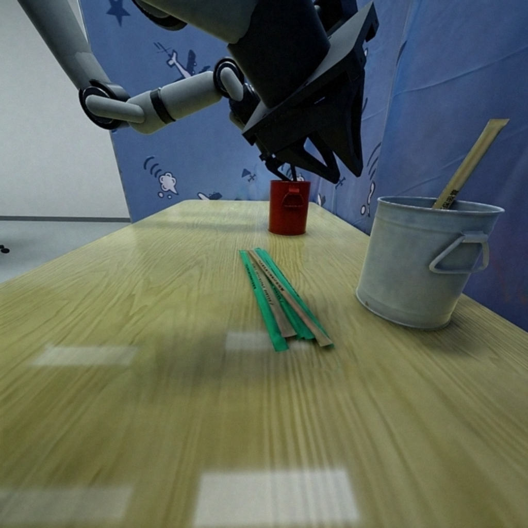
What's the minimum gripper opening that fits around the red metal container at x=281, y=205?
Maybe 9.1 cm.
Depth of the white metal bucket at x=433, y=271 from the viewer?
17.9 cm from the camera.
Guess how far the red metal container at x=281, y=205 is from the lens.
Looks like 46.4 cm.
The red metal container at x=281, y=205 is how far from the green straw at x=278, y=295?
About 27.2 cm apart.
